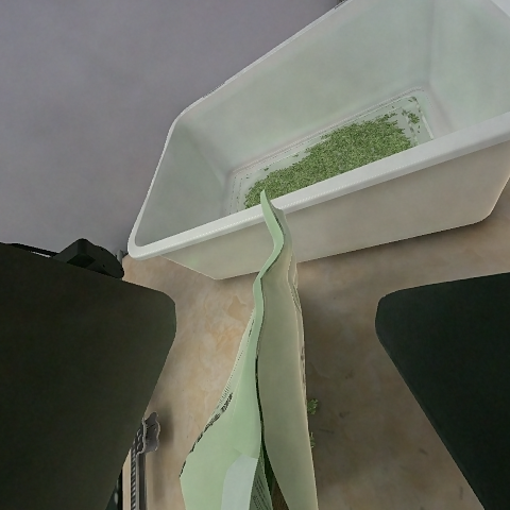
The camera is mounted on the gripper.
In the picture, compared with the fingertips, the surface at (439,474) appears lower.
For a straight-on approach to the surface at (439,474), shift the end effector 13.6 centimetres right and 19.9 centimetres down.
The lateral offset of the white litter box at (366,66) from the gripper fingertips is 15.9 centimetres right.
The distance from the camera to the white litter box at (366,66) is 38.6 centimetres.
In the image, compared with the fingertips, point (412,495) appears lower.
